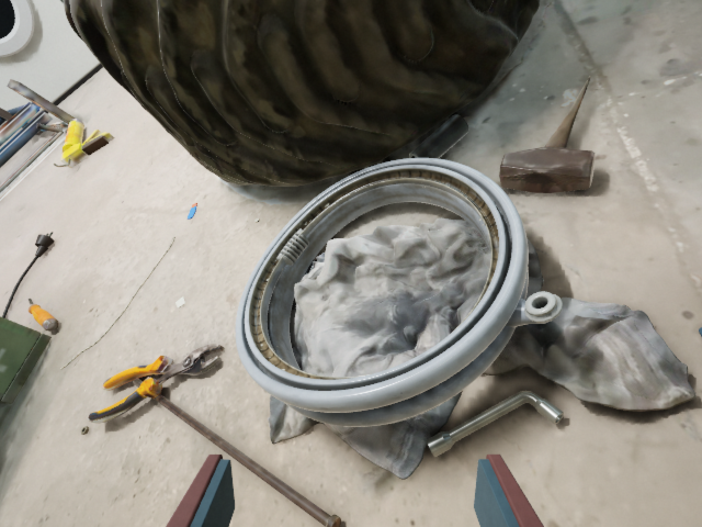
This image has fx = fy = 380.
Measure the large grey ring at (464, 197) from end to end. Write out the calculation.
Real size ≈ 29.9 cm
Edges: (265, 390), (509, 199)
Apparent size = √((509 − 265)² + (390 − 199)²) = 310 px
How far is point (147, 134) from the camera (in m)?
1.171
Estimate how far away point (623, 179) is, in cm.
42.6
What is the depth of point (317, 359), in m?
0.434
